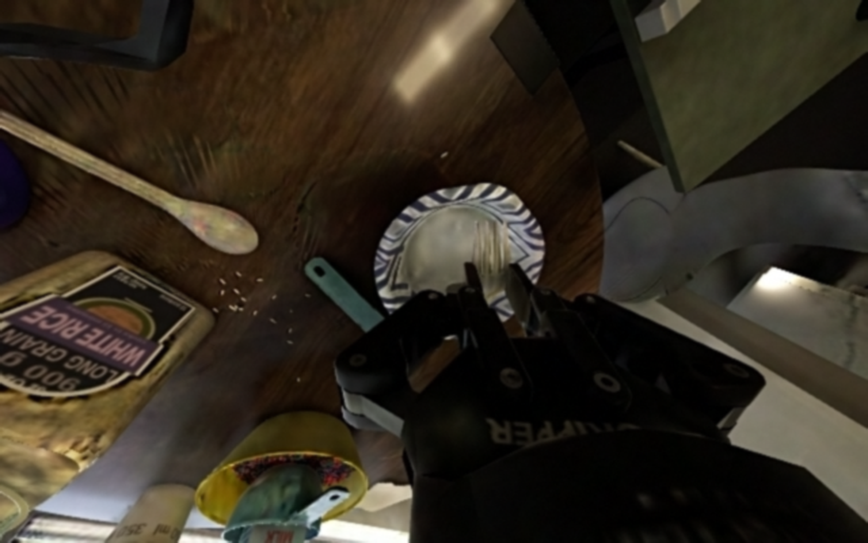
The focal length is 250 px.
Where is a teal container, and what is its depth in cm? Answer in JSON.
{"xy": [290, 485], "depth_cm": 26.0}
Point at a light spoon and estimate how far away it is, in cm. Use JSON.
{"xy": [242, 240], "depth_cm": 20.1}
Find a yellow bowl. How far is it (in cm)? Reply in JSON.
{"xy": [219, 497], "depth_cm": 28.7}
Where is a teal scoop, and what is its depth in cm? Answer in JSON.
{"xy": [369, 316], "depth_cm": 23.7}
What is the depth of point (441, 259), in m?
0.248
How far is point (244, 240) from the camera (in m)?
0.202
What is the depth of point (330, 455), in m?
0.263
